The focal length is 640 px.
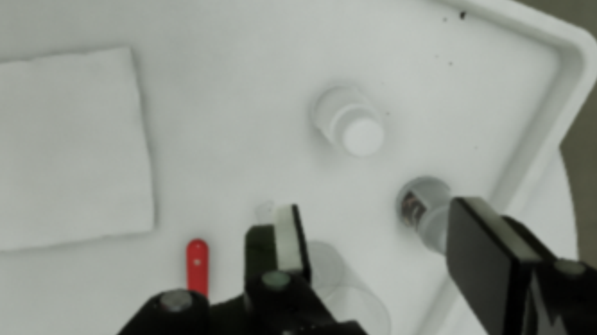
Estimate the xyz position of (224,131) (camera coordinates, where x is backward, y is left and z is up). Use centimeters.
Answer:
(-46.9, 5.5, 2.6)

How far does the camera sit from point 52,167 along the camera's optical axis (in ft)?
1.478

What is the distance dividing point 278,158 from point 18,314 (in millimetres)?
242

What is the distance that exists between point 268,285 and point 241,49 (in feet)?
1.151

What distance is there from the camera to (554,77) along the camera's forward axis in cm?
49.8

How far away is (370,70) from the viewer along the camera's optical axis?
1.550ft

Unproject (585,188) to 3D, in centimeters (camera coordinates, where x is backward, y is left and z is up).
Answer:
(-142.1, -60.2, -4.6)

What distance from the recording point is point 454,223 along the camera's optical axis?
16.1 cm

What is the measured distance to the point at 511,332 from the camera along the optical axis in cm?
13.5

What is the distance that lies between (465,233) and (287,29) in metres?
0.321

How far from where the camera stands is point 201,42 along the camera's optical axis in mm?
443

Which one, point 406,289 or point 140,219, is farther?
point 406,289

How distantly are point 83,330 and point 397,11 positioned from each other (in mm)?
347

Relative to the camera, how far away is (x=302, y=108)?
1.553 feet

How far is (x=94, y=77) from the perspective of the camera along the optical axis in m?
0.433

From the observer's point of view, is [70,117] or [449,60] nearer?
[70,117]

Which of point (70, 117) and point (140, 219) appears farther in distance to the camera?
point (140, 219)
